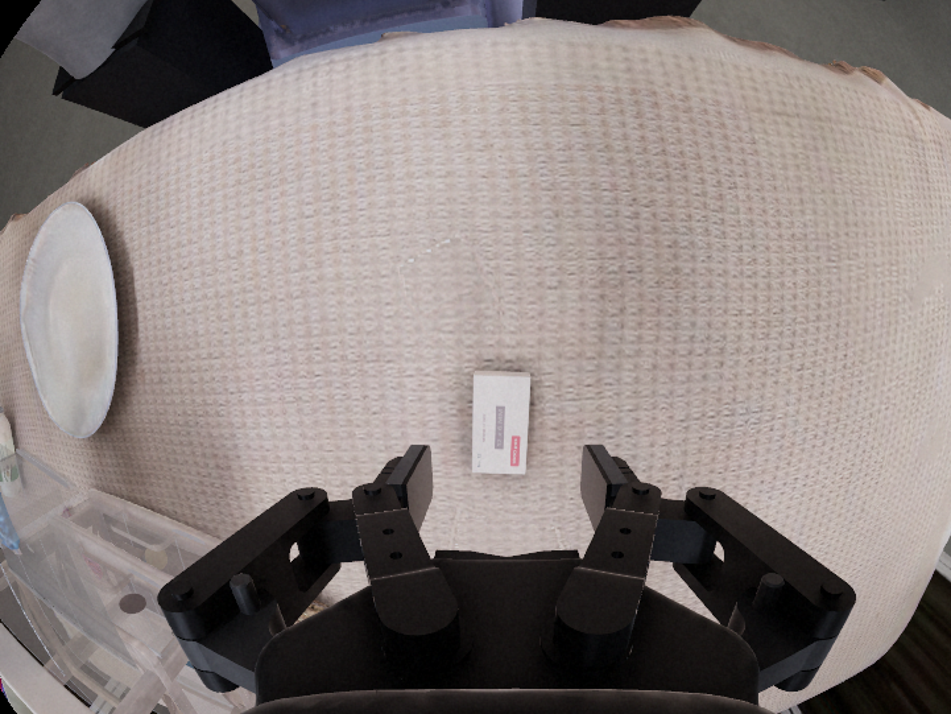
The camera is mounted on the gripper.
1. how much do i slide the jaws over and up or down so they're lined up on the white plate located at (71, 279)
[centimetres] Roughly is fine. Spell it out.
Thirty-eight centimetres left / eleven centimetres up
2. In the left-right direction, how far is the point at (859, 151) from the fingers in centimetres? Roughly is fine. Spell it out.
Twenty-seven centimetres right
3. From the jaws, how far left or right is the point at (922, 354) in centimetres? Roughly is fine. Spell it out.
Thirty-seven centimetres right
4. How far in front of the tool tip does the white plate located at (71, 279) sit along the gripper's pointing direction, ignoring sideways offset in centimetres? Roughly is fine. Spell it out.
Eight centimetres
